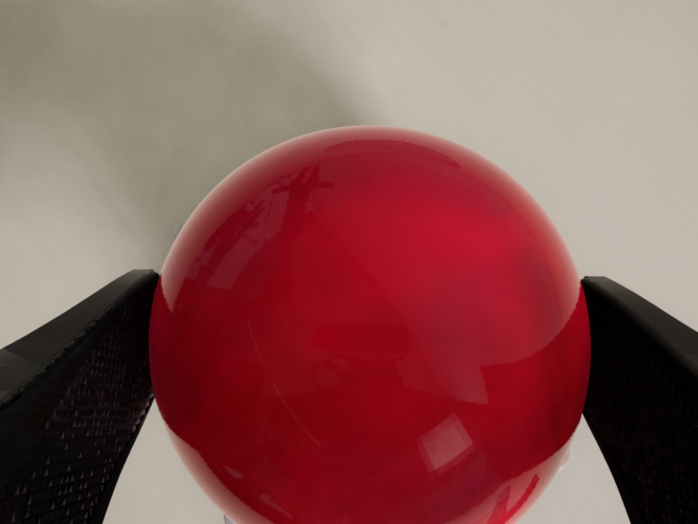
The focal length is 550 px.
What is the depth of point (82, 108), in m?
0.202
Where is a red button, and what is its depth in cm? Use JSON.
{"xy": [388, 401], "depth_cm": 8.1}
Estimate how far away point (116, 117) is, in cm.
20.1
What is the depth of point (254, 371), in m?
0.084
